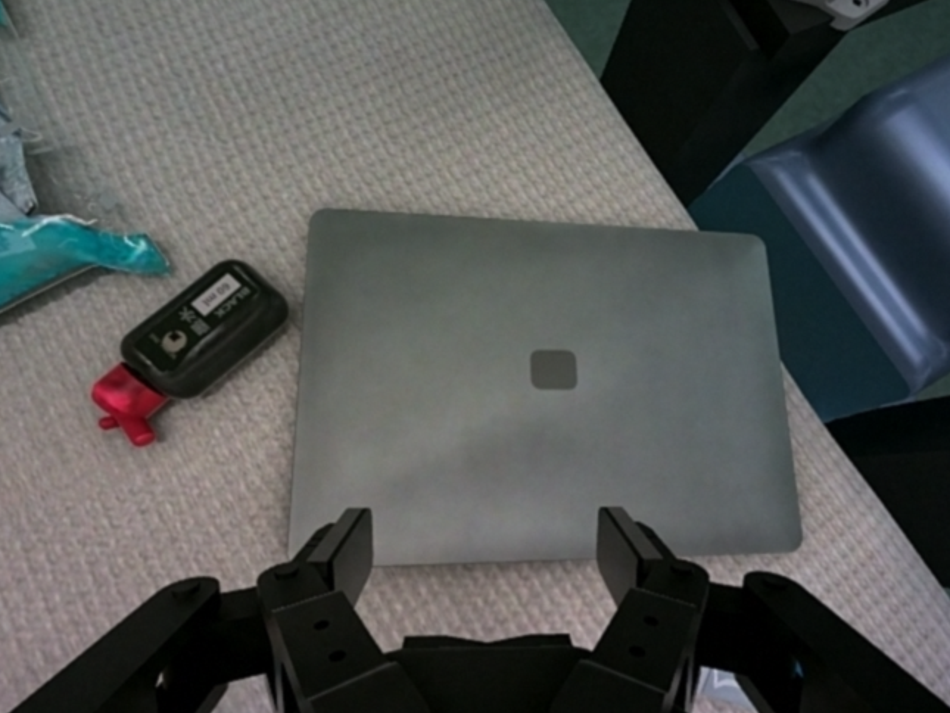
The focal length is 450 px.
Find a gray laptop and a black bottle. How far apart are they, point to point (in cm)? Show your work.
Gray laptop: pixel (483, 410), depth: about 26.8 cm
Black bottle: pixel (196, 317), depth: about 24.5 cm
Difference across the image: about 16.2 cm
Depth difference = 26.8 - 24.5 = 2.3 cm
Straight-line distance = sqrt(difference across the image^2 + depth difference^2) = sqrt(16.2^2 + 2.3^2) = 16.4 cm
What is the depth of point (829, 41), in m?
0.420
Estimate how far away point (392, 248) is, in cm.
28.0
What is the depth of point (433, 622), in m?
0.258
